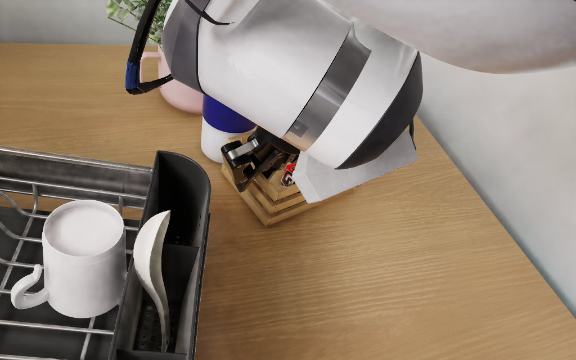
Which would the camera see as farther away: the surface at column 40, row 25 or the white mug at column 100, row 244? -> surface at column 40, row 25
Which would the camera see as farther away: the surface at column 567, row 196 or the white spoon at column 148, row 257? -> surface at column 567, row 196
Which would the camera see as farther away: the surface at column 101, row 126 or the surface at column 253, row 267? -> surface at column 101, row 126
